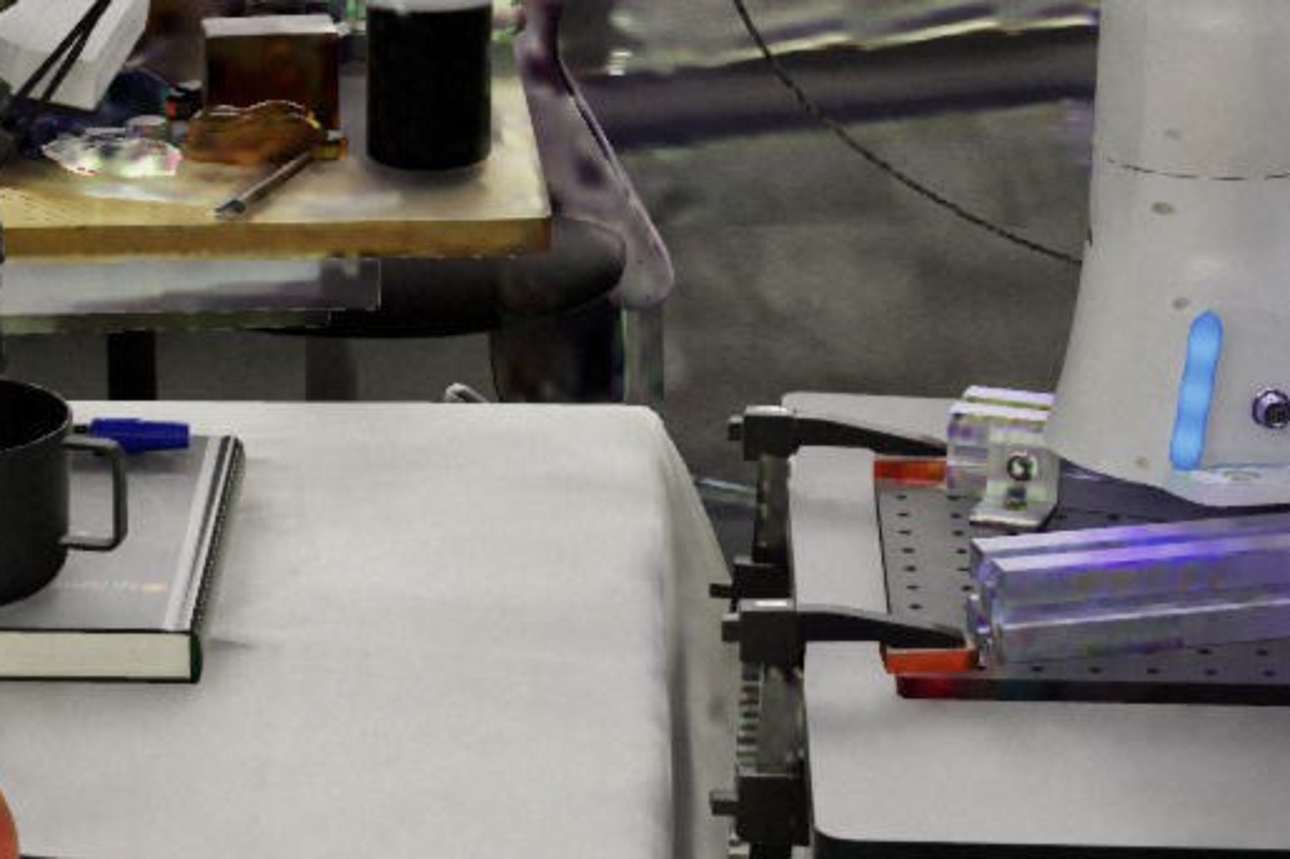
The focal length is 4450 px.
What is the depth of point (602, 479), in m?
2.329
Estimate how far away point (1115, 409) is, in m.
2.033
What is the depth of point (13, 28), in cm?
190.2
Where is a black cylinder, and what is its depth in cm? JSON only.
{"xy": [422, 96], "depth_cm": 263.9}
